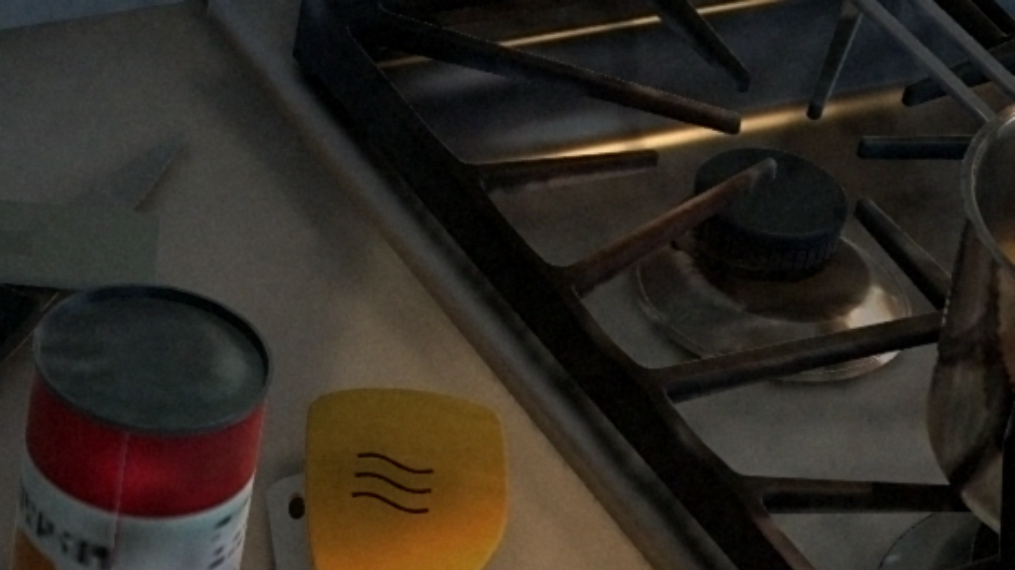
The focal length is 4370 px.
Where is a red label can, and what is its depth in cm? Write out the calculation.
Position in the image: (93, 480)
Opposite edges: (20, 478), (248, 505)
Size in the image = √((248 - 20)² + (505 - 478)²) = 230 px
Real size ≈ 7.3 cm
Depth = focal length × real size / size in the image = 4370 × 7.3 / 230 = 138.7 cm
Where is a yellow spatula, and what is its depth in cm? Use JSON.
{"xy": [443, 523], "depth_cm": 147.0}
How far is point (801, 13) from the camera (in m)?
1.79
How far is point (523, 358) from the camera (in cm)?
156.8
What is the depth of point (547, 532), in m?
1.51
